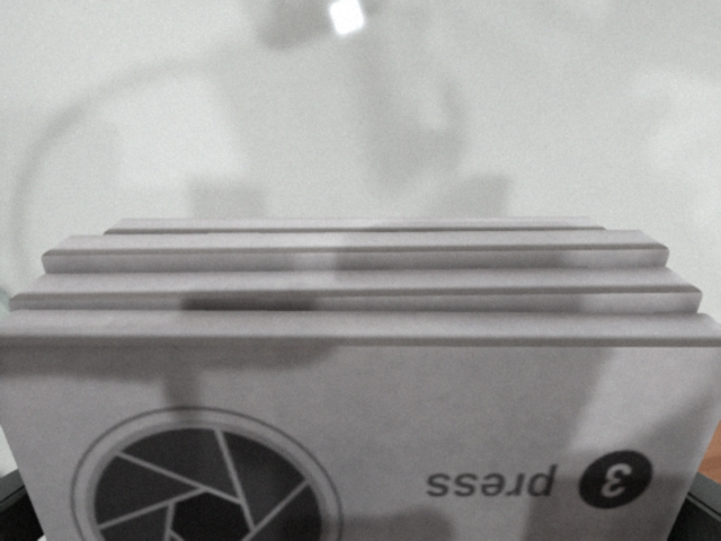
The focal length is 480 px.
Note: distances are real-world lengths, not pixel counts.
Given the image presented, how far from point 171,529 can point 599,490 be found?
0.059m

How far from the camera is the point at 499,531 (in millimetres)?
68

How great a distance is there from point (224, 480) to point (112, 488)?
0.015 metres

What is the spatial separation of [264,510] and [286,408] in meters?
0.018

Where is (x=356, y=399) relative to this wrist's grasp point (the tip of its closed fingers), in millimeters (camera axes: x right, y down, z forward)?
(2, -21, -41)

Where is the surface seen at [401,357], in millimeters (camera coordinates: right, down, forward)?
(5, 10, 55)

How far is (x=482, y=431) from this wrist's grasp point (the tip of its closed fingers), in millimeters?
45

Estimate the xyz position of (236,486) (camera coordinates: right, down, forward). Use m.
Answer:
(-0.016, 0.028, 0.063)

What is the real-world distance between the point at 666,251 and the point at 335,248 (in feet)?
0.155

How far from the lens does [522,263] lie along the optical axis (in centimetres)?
6.8

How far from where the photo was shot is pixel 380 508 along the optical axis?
0.065 metres

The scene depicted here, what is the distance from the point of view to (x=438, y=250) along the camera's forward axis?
0.222 feet

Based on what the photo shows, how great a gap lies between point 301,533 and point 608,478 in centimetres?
4.3

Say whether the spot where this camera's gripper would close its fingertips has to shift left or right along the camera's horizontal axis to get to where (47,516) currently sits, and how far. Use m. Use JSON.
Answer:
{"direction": "left", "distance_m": 0.040}

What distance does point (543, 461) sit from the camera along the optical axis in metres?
0.062

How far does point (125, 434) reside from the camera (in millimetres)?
59

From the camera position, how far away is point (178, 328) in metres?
0.056

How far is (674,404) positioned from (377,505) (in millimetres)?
40

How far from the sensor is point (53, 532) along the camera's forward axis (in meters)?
0.066

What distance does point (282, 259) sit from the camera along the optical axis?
67 millimetres

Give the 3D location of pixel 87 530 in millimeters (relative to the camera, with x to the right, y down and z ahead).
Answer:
(-38, 36, 66)
